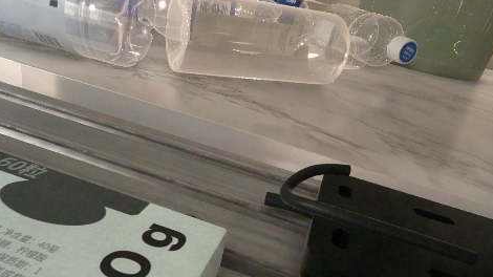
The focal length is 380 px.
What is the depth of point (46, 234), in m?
0.090
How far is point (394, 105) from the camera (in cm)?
34.0
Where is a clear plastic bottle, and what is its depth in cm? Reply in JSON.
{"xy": [12, 0], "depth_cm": 24.7}
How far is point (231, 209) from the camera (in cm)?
15.6
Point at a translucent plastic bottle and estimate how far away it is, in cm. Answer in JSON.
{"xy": [290, 50], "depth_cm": 29.1}
